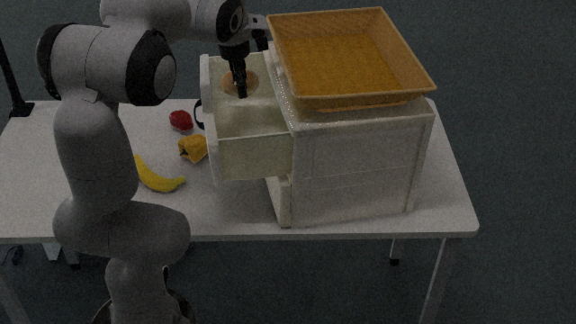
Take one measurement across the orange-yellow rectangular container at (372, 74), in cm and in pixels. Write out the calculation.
Physical size ≈ 33.5 cm
Edge pixels: (281, 65), (412, 51)
Size in the image = sqrt((412 - 281)^2 + (65 - 51)^2) = 132 px
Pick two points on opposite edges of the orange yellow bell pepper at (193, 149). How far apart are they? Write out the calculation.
Physical size ≈ 8.2 cm
Edge pixels: (190, 136), (196, 162)
Size in the image = sqrt((196 - 190)^2 + (162 - 136)^2) = 27 px
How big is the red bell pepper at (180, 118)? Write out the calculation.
Physical size ≈ 7.1 cm
Edge pixels: (179, 109), (183, 131)
Size in the image = sqrt((183 - 179)^2 + (131 - 109)^2) = 22 px
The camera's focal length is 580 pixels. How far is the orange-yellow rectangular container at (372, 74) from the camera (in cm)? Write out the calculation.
Depth = focal length * physical size / size in the image = 580 * 33.5 / 132 = 147.2 cm
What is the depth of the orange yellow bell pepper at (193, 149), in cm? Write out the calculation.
Depth = focal length * physical size / size in the image = 580 * 8.2 / 27 = 176.1 cm
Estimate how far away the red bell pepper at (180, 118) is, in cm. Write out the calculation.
Depth = focal length * physical size / size in the image = 580 * 7.1 / 22 = 187.2 cm
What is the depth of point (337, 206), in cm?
149.8
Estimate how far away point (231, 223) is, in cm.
153.3
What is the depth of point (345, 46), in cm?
155.3
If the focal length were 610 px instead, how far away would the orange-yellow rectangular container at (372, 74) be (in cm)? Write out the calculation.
Depth = focal length * physical size / size in the image = 610 * 33.5 / 132 = 154.8 cm
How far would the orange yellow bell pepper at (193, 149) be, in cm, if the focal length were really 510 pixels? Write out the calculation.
Depth = focal length * physical size / size in the image = 510 * 8.2 / 27 = 154.9 cm
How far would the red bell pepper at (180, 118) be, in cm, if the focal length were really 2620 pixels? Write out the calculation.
Depth = focal length * physical size / size in the image = 2620 * 7.1 / 22 = 845.5 cm
